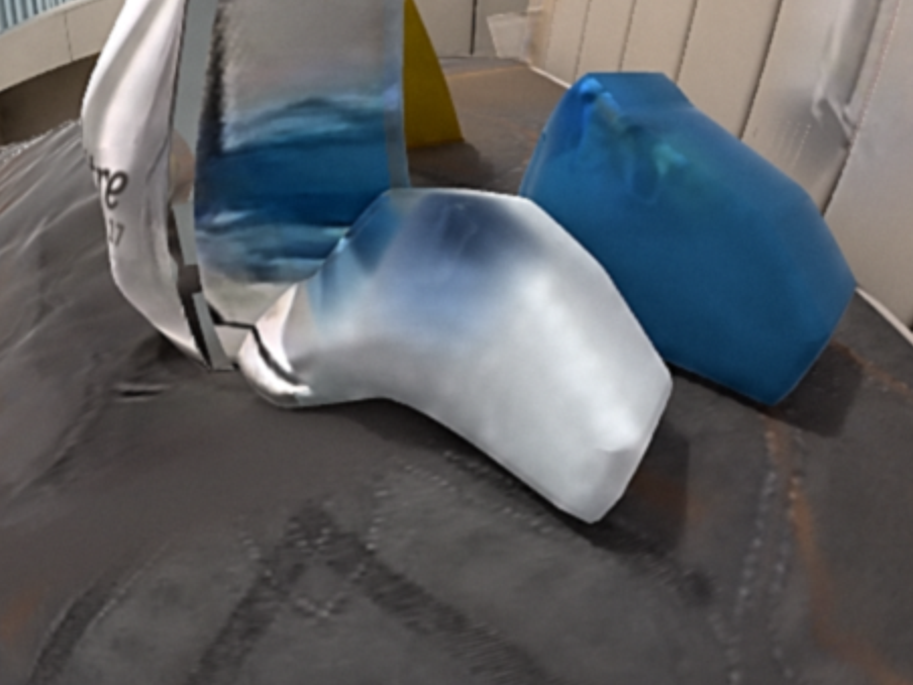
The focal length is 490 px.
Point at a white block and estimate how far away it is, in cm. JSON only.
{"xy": [495, 281], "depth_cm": 19.5}
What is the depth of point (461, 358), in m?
0.209
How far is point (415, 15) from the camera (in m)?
0.415
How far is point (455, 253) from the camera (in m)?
0.204
